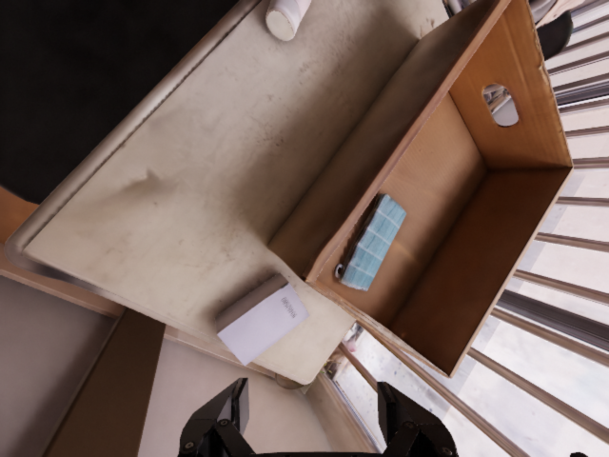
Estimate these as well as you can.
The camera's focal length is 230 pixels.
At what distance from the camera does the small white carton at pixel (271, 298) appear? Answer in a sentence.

From the viewpoint of this photo, the small white carton at pixel (271, 298) is 0.249 meters away.

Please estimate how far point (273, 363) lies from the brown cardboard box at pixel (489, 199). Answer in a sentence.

The brown cardboard box at pixel (489, 199) lies at a distance from point (273, 363) of about 0.429 meters.

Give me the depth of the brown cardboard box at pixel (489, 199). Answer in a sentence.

From the look of it, the brown cardboard box at pixel (489, 199) is 0.382 meters from the camera.

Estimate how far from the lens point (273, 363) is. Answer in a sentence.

The estimated depth of point (273, 363) from the camera is 0.304 meters.

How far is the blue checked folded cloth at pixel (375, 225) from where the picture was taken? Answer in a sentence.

From the lens, the blue checked folded cloth at pixel (375, 225) is about 0.310 meters away.

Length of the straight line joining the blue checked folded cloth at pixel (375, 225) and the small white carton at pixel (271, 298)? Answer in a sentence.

The Euclidean distance from the blue checked folded cloth at pixel (375, 225) to the small white carton at pixel (271, 298) measures 0.168 meters.

